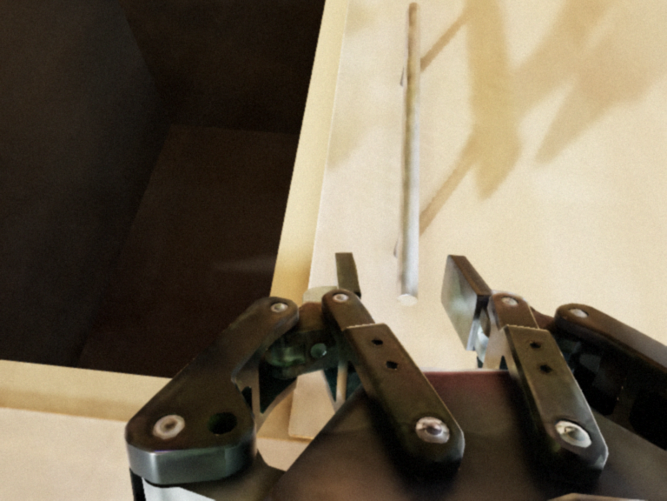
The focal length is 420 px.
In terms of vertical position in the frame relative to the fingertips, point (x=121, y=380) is further down.
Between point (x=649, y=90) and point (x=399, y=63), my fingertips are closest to point (x=399, y=63).
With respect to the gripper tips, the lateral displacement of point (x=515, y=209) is 7.7 centimeters to the right.
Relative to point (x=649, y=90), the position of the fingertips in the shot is lower.
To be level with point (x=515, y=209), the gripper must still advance 6.4 centimeters.
